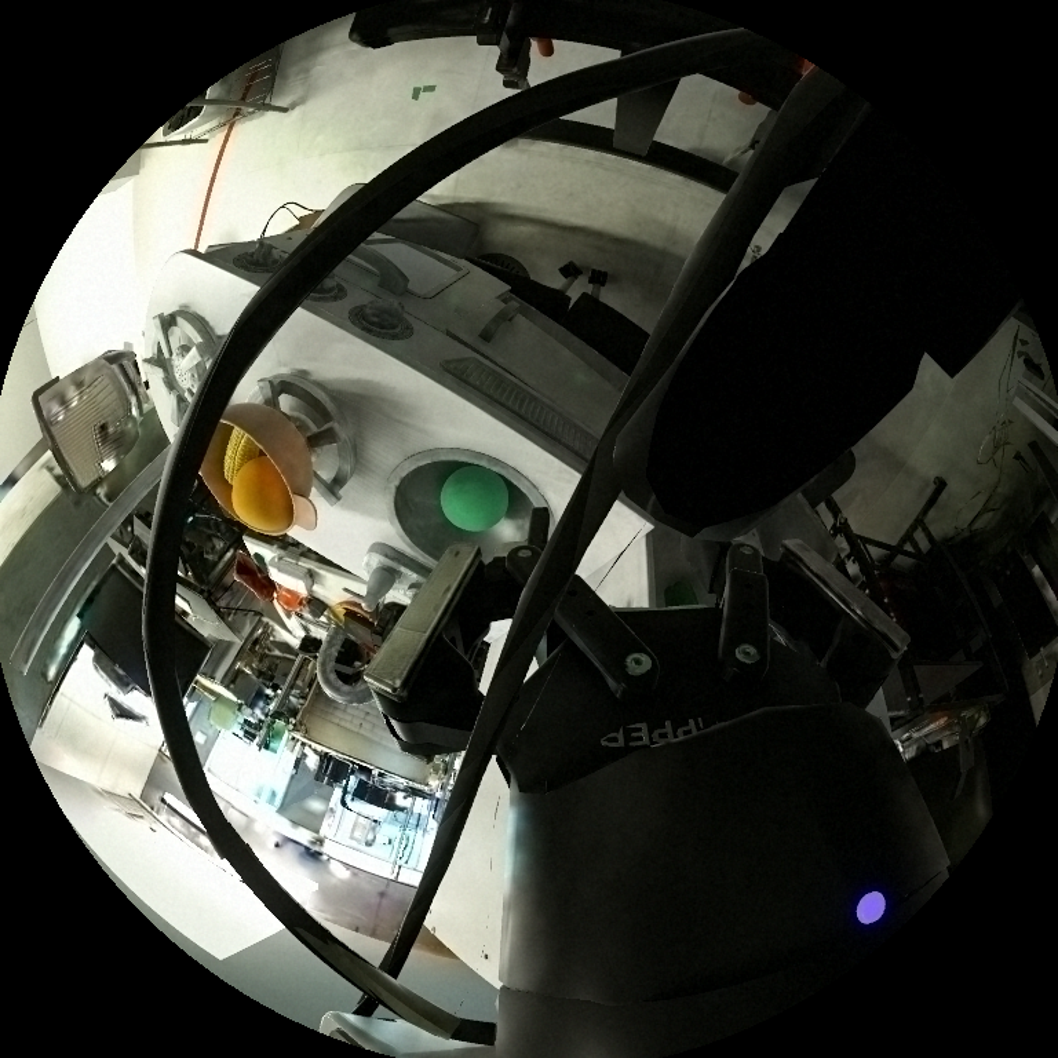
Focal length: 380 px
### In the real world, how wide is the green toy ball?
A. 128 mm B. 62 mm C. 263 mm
B

